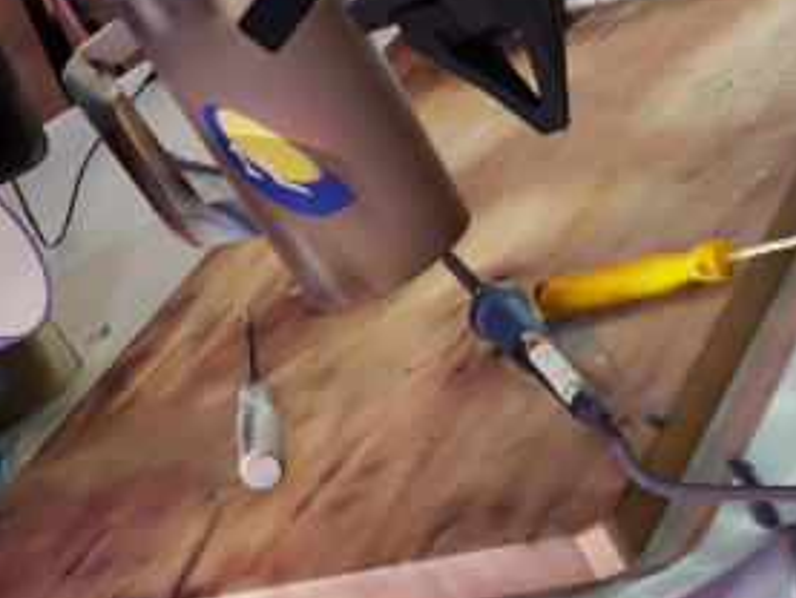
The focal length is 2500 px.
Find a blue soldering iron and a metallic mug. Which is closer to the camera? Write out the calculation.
Blue soldering iron: pixel (535, 355), depth ≈ 109.1 cm
Metallic mug: pixel (372, 194), depth ≈ 128.1 cm
Depths: 109.1 < 128.1
Answer: blue soldering iron
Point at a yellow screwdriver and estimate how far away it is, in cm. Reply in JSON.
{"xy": [682, 265], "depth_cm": 110.9}
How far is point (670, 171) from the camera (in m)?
1.25
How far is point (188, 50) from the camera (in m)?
1.26
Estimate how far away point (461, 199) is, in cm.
132.7
